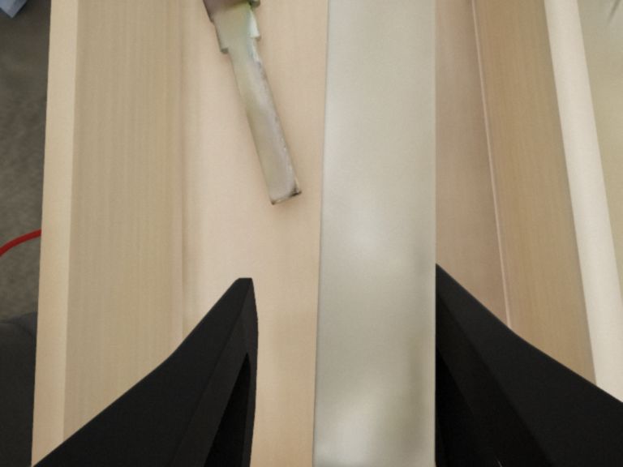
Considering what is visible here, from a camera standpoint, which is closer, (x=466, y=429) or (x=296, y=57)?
(x=466, y=429)

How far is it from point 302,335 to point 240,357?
15.7 cm

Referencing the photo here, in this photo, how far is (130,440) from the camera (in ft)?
0.210

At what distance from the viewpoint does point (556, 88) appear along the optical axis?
16.0 centimetres

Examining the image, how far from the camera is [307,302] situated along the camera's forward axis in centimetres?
25.5

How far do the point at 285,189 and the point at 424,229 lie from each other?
177 mm

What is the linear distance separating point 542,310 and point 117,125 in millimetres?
157

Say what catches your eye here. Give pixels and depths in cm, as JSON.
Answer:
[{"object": "brush", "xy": [234, 20], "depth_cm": 27.5}]

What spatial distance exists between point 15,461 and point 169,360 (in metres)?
0.661

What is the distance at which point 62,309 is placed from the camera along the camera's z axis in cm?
16.5

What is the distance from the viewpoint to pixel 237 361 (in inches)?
3.74

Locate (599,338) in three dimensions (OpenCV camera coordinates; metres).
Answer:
(0.072, 0.026, 0.147)

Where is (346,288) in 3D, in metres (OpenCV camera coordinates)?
(0.005, 0.008, 0.082)

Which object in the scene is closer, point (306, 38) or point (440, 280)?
point (440, 280)

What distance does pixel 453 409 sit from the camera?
0.100 metres

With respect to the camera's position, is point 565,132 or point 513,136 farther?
point 513,136

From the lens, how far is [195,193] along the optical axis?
27.0 cm

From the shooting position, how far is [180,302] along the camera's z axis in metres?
0.259
